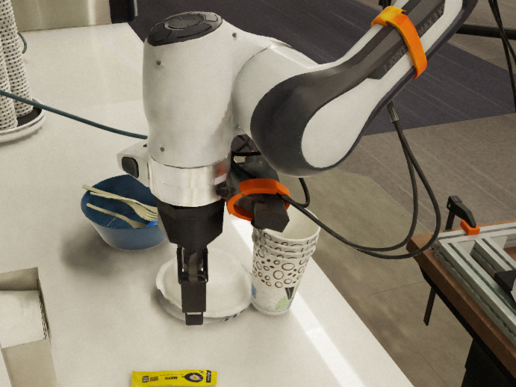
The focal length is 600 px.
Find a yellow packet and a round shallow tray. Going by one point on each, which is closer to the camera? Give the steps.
Yellow packet: at (192, 378), depth ≈ 75.4 cm
Round shallow tray: at (24, 128), depth ≈ 131.3 cm
Comparison: 75.4 < 131.3
Answer: yellow packet
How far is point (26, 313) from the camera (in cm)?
74.8
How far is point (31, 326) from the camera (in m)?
0.728
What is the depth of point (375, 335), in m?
2.048
